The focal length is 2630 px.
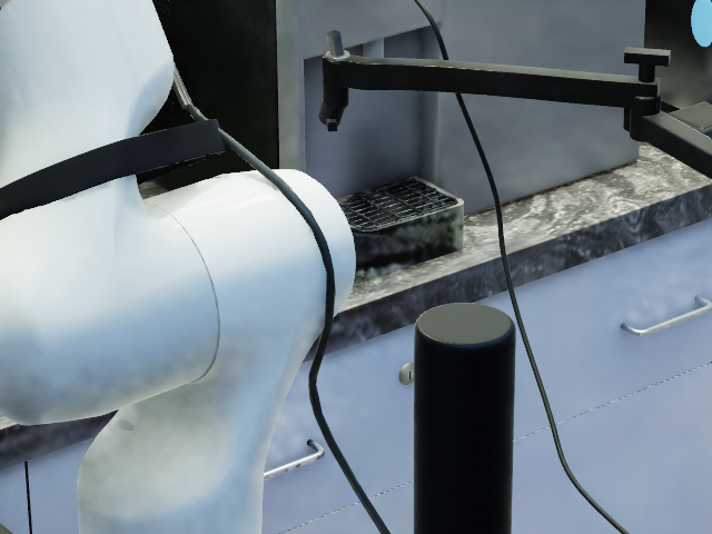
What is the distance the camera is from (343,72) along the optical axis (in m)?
1.947

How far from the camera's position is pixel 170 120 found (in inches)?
99.74

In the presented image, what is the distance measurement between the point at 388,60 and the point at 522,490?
761 millimetres

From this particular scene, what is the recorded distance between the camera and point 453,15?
242.0 centimetres

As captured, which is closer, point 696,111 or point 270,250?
point 270,250

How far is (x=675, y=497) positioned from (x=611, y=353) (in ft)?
0.741

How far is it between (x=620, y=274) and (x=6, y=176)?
46.23 inches

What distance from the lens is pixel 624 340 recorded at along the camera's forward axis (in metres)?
2.609

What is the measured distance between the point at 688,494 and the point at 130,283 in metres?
1.404

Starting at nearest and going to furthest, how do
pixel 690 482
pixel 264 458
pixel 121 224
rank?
pixel 121 224 < pixel 264 458 < pixel 690 482

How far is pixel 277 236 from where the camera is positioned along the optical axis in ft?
4.971

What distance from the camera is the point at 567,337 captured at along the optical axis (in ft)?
8.386

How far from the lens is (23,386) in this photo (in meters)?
1.439

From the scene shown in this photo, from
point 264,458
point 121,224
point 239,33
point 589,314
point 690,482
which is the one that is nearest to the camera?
point 121,224

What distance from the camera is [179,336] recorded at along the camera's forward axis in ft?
4.834

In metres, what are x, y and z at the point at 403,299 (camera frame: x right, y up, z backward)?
(0.043, -0.030, -2.388)

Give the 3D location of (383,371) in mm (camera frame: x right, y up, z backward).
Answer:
(25, -95, -2416)

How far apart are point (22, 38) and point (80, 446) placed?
799mm

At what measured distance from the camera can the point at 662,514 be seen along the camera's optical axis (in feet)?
8.995

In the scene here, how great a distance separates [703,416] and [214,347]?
1.312 metres

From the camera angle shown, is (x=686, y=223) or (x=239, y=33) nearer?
(x=239, y=33)

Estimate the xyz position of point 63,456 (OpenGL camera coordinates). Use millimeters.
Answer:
(-246, -160, -2218)

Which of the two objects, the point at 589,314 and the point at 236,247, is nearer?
the point at 236,247
